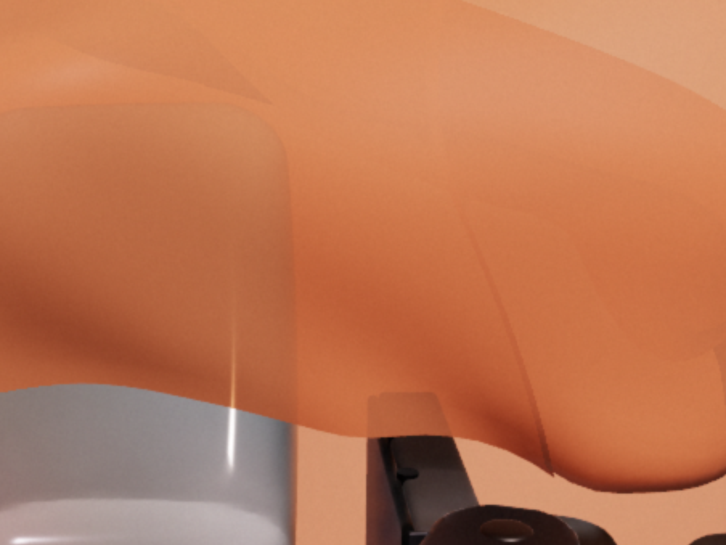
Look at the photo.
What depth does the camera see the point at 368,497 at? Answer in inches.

6.8 inches

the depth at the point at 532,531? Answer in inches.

5.2 inches

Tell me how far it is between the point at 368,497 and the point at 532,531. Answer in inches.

1.7 inches

